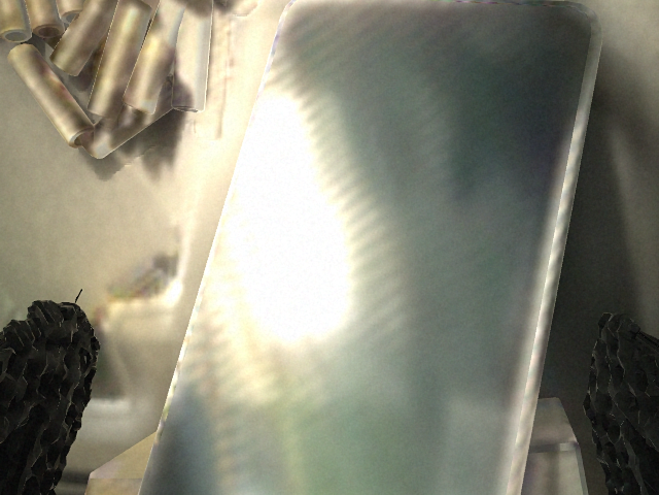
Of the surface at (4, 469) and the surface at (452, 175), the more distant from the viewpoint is the surface at (452, 175).
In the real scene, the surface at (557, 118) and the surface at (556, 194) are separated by 0.016 m, point to point.
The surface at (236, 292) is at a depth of 0.118 m.
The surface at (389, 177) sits 0.116 m from the camera.
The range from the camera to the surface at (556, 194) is 0.106 m.
